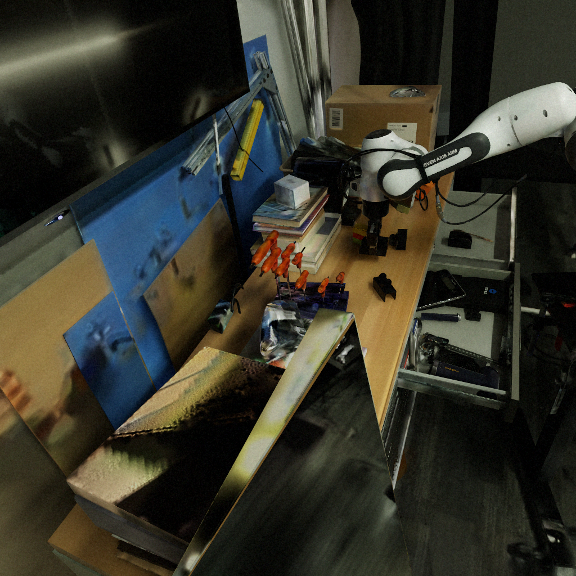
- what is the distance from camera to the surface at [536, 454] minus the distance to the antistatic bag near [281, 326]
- ~0.61 meters
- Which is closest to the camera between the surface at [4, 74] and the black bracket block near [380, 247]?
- the surface at [4, 74]
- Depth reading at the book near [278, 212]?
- ~1.32 meters
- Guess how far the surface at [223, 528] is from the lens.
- ~0.38 meters
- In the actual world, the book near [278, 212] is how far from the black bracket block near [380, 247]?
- ~0.33 meters
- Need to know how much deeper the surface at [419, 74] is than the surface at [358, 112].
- ~0.38 meters
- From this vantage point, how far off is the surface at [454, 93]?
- ~2.18 meters
